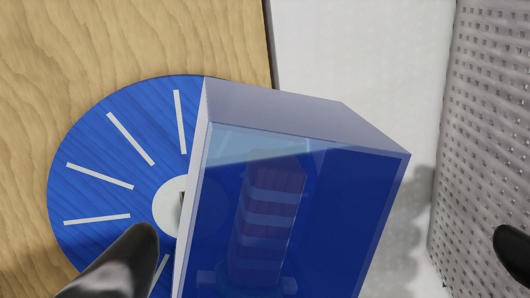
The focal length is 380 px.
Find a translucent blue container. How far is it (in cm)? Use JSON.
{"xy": [263, 170], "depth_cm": 9.9}
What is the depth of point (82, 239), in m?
0.160
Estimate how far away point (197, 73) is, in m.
0.146
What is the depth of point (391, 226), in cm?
18.9
